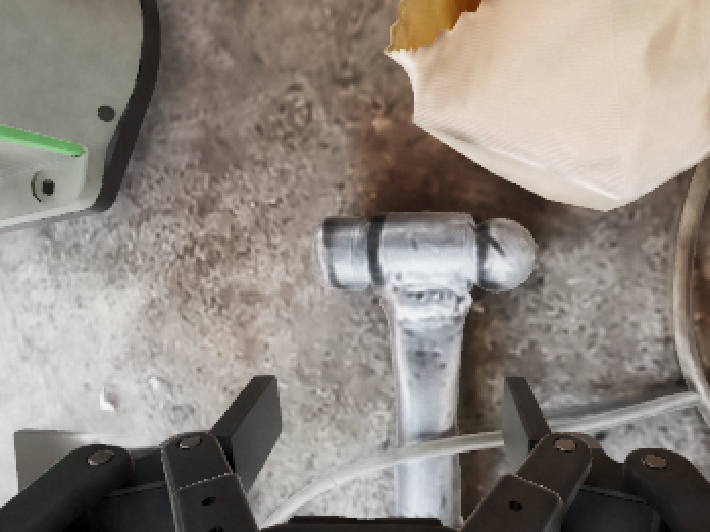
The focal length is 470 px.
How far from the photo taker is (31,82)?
9.23 inches

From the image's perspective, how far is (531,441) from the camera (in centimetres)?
10.7

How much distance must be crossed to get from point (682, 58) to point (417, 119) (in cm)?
8.0

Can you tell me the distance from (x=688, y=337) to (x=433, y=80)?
0.15m

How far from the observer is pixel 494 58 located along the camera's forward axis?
140mm

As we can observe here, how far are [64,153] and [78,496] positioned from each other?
0.676 feet

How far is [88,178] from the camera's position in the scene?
0.878 feet

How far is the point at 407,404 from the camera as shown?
20.6 centimetres

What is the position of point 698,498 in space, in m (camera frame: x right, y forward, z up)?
(0.068, 0.077, -0.045)

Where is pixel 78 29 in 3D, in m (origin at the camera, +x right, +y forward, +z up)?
(-0.112, 0.242, 0.099)

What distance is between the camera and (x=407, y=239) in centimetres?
20.0

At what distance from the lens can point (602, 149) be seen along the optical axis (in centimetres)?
15.1

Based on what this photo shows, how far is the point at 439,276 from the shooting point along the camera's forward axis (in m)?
0.20
